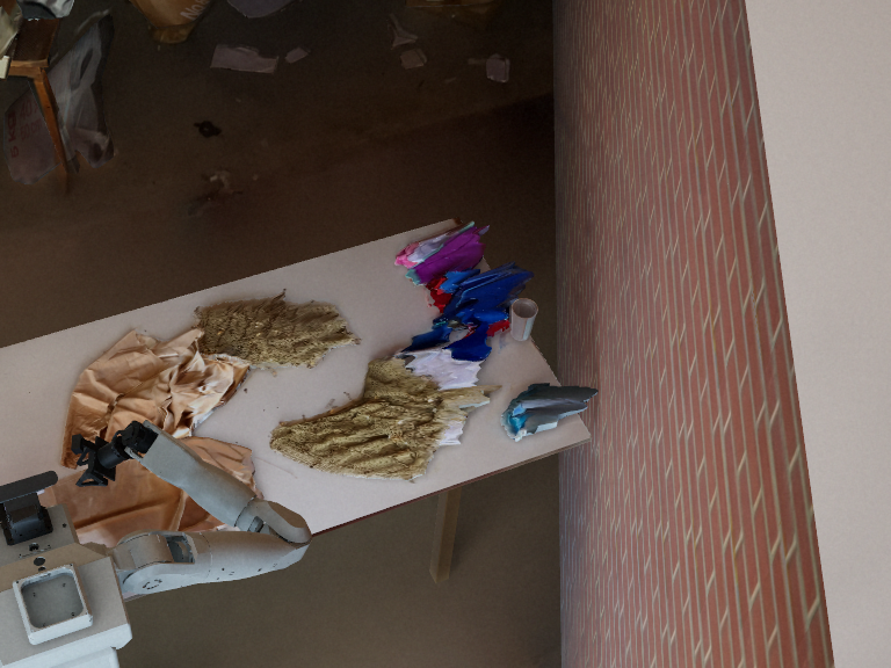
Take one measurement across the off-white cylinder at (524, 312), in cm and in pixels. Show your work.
Physical size ≈ 12.4 cm
Endpoints: (524, 298), (524, 339)
Size in the image = 339 - 298 = 41 px
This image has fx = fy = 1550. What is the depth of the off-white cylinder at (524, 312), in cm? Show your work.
Depth = focal length * physical size / size in the image = 1550 * 12.4 / 41 = 468.8 cm
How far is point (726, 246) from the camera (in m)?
2.849
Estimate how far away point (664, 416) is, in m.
3.367
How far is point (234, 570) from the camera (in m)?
3.517
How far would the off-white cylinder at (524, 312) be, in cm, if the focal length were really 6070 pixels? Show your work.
Depth = focal length * physical size / size in the image = 6070 * 12.4 / 41 = 1835.8 cm
